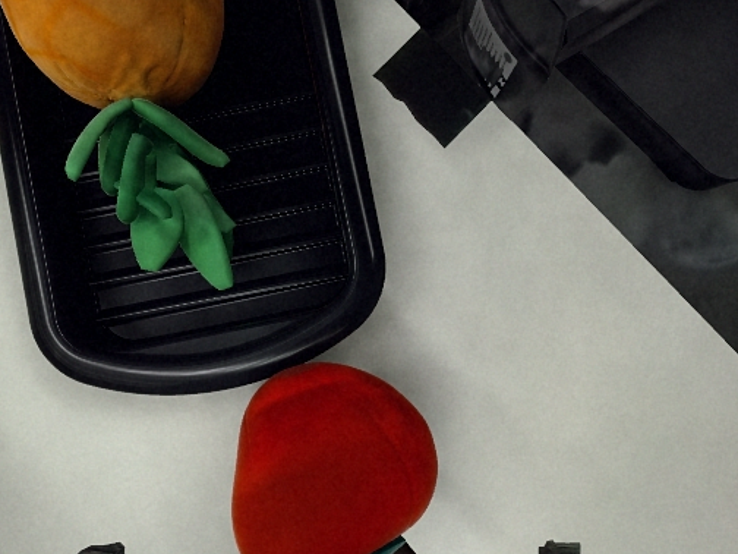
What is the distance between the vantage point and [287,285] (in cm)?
21.3

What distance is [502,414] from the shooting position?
22.0 cm

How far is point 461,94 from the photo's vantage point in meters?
0.23

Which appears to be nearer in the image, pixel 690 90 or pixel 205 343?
pixel 205 343

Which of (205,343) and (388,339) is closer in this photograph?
(205,343)

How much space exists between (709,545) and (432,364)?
0.16 meters

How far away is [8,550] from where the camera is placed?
0.660 feet

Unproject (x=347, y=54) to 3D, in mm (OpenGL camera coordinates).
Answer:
(-11, 110, -226)

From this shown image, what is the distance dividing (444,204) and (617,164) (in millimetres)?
985

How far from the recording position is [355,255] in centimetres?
18.7

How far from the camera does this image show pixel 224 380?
7.22 inches

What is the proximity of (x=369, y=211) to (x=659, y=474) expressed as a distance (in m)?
0.19

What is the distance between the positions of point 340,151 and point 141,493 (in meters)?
0.18

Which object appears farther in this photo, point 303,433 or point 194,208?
point 194,208

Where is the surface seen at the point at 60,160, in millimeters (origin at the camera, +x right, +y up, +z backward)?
(-145, 55, -205)

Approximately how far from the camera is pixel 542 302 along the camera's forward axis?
22.5 centimetres

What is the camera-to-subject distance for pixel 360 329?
0.716 feet
